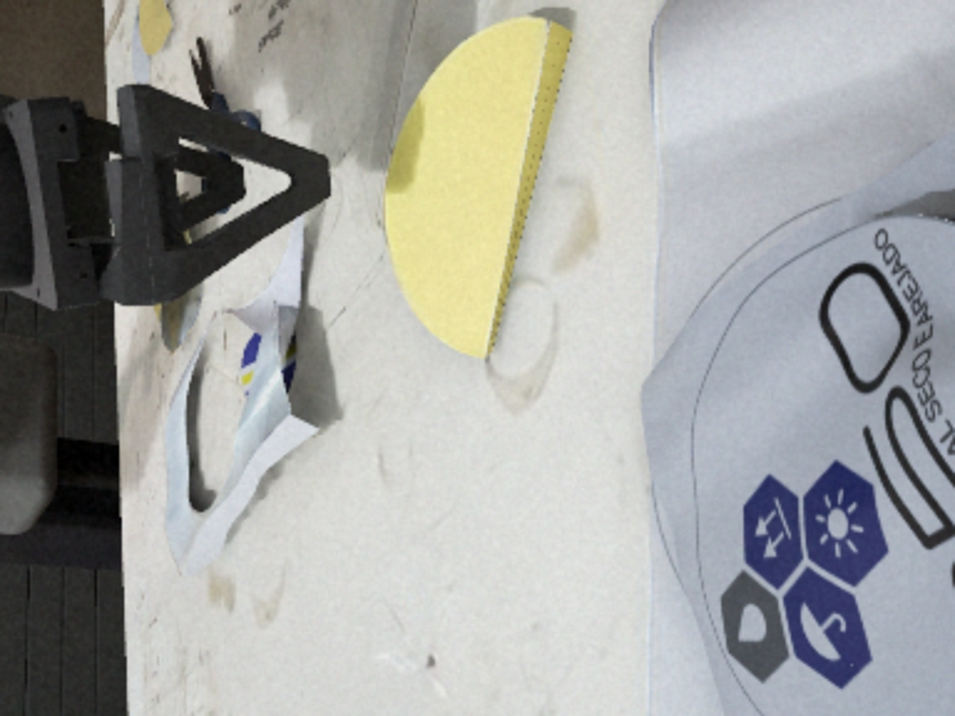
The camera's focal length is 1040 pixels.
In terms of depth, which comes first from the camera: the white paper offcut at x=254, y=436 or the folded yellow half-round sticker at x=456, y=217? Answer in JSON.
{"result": "folded yellow half-round sticker"}
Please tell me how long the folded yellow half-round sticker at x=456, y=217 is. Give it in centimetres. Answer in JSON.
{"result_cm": 11.2}
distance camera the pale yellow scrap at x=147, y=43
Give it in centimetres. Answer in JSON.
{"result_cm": 81.9}
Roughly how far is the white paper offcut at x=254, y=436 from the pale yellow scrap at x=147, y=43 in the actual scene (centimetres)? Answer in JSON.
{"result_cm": 45.6}
